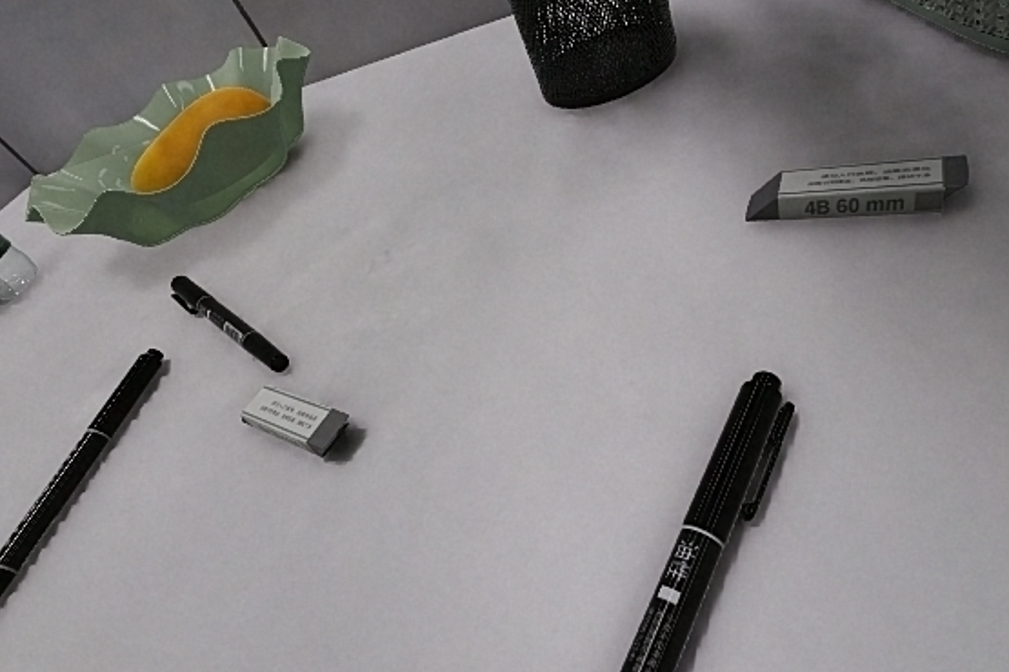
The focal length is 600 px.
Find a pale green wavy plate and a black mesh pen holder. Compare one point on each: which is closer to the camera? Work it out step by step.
Pale green wavy plate: at (239, 168), depth ≈ 38.6 cm
Black mesh pen holder: at (600, 89), depth ≈ 32.7 cm
Compare the depths: 32.7 < 38.6
Closer to the camera: black mesh pen holder
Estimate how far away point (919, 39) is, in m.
0.26
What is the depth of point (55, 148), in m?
0.69
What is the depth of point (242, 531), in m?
0.21
